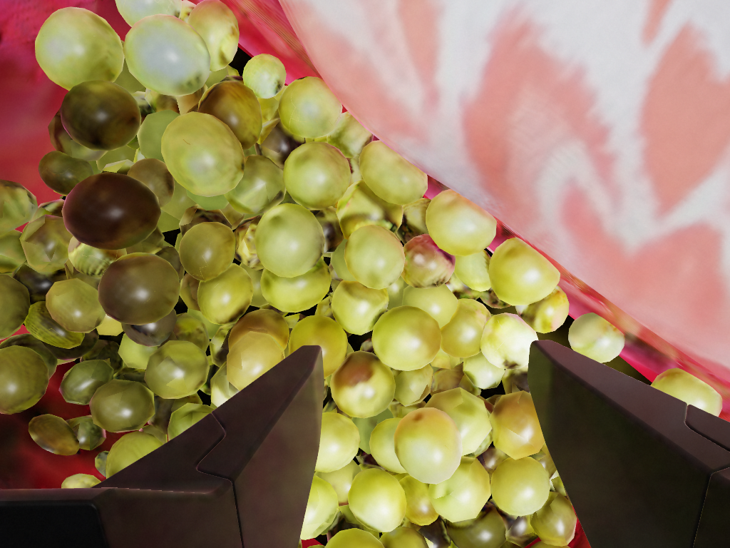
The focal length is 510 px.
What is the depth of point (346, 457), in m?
0.260
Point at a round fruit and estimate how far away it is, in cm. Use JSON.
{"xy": [418, 448], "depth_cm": 22.4}
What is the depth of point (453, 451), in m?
0.226
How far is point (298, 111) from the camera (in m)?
0.228
